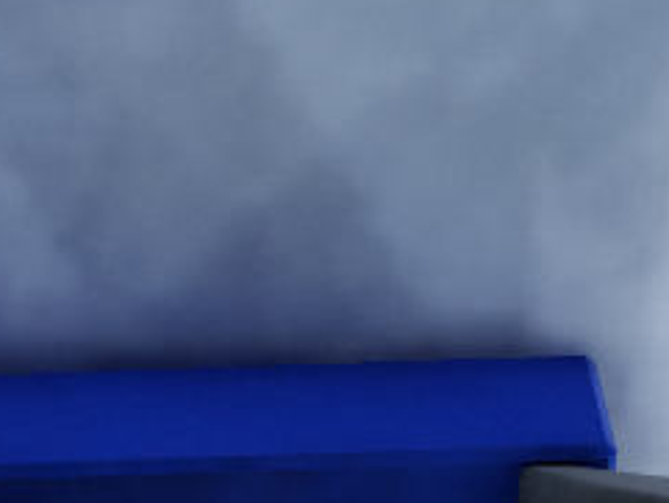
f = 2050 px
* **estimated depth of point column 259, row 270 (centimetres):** 8.6
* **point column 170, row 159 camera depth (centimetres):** 8.3
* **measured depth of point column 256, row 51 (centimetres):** 8.0
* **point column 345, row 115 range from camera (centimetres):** 8.2
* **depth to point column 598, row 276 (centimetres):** 8.8
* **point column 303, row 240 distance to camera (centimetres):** 8.5
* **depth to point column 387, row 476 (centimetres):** 8.5
